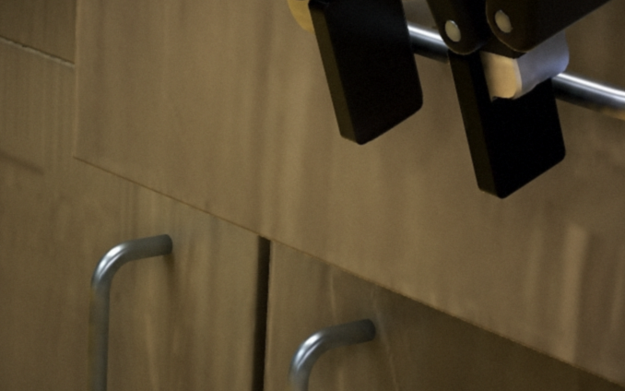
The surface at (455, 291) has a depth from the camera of 26.7 inches.
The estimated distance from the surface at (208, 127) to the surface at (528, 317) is 5.3 inches.
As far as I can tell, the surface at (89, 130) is 31.5 inches from the camera.
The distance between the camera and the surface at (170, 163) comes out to 30.3 inches.
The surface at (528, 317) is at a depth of 25.9 inches.
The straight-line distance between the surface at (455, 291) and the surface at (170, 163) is 4.9 inches.
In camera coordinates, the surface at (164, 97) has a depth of 30.2 inches.
